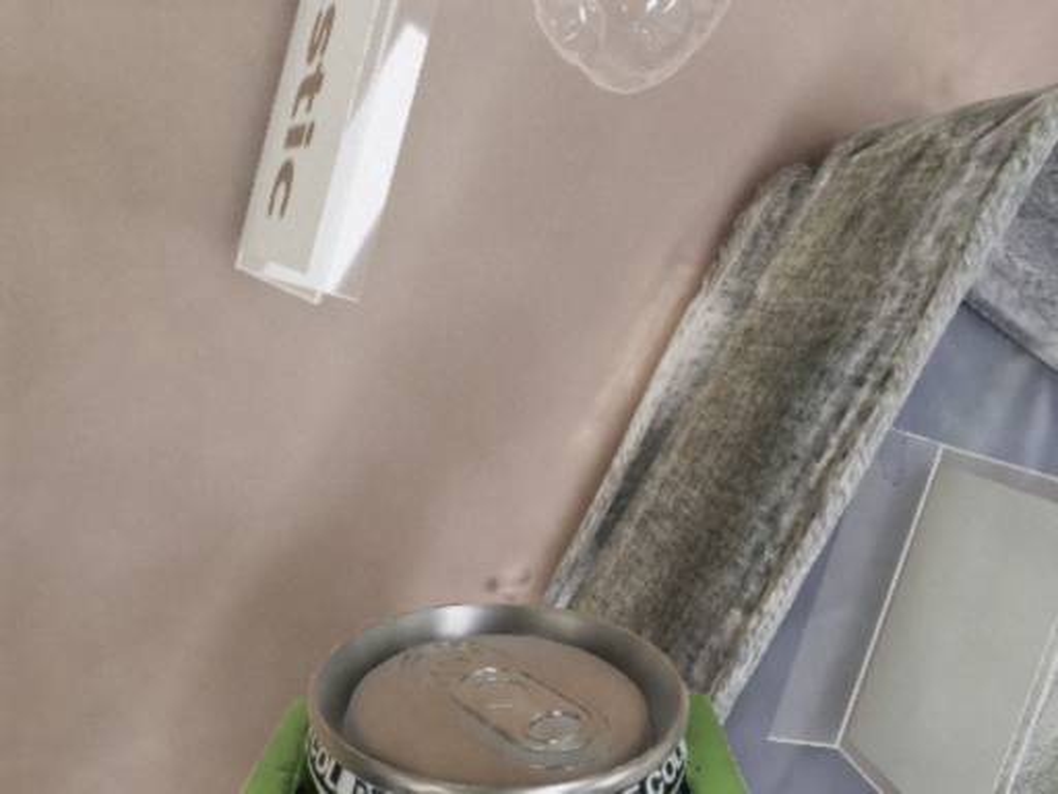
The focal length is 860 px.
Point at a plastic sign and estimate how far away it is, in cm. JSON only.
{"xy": [333, 133], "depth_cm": 16.7}
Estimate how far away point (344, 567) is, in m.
0.253
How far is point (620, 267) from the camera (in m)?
0.266
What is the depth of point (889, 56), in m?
0.285
